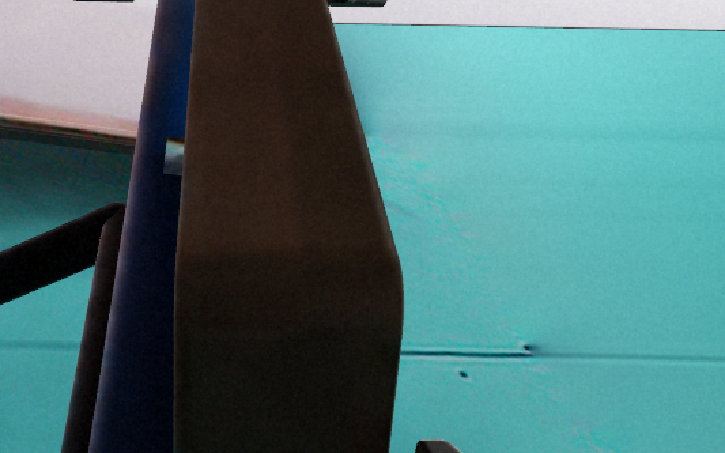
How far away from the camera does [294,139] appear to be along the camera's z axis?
0.096 meters

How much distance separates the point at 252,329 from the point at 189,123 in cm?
2.8

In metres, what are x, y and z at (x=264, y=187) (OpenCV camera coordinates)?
(-0.008, -0.003, 0.088)

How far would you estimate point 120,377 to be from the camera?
20.4 centimetres

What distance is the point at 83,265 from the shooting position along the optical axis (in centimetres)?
38.2

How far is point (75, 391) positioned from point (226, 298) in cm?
23.7

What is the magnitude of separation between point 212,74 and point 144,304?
0.125 meters

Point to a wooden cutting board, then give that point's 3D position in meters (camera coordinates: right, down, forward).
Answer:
(302,261), at (-0.004, 0.003, 0.079)

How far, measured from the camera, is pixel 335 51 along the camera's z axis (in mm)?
117

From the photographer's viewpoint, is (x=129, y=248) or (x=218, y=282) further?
(x=129, y=248)

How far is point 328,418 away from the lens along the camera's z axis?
8.2 cm

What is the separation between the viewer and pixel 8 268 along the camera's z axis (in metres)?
0.381

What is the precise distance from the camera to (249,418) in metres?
0.082

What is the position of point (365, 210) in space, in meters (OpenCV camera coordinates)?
(0.000, -0.001, 0.086)

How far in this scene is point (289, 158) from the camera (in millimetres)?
92

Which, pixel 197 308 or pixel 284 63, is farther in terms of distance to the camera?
pixel 284 63

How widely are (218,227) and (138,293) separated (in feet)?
0.497

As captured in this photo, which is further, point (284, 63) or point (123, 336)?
point (123, 336)
